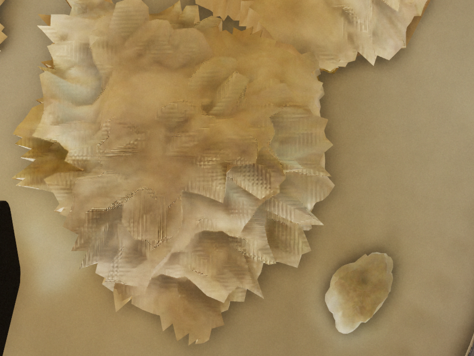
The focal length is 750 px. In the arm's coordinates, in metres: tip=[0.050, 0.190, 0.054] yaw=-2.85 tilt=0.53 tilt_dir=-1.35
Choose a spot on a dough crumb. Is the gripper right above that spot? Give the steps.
Dough crumb: at (353, 299)
Going straight down, the gripper lands at: (248, 228)
Error right in the picture ≈ 0.023 m
Error up in the picture ≈ -0.015 m
Picture right, in the arm's axes = (cos(yaw), sin(yaw)) = (cos(-2.85), sin(-2.85)) = (-0.958, -0.287)
Picture up, in the arm's axes = (-sin(yaw), cos(yaw)) = (0.287, -0.958)
Move = error right × picture right + error up × picture up = 0.023 × (-0.958, -0.287) + (-0.015) × (0.287, -0.958) = (-0.026, 0.008) m
Target = tip + move = (0.050, 0.190) + (-0.026, 0.008) = (0.024, 0.198) m
Distance to move = √((-0.026)² + 0.008²) = 0.027 m
Lined up (within 0.02 m)? 0.027 ≥ 0.02, so no
